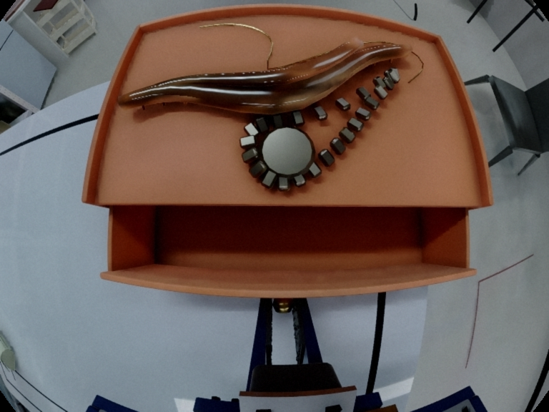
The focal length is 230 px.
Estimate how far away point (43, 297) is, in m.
0.17
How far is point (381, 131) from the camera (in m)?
0.11
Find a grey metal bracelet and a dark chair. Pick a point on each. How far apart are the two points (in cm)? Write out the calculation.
Grey metal bracelet: at (279, 161), depth ~ 9.8 cm
Dark chair: at (514, 120), depth ~ 65.6 cm
Gap across the image ~ 133.9 cm
Depth gap = 65.6 - 9.8 = 55.8 cm
Straight-line distance = sqrt(gap across the image**2 + depth gap**2) = sqrt(133.9**2 + 55.8**2) = 145.1 cm
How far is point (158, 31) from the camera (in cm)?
12.2
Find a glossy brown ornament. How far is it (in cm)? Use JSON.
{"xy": [319, 71], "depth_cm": 9.2}
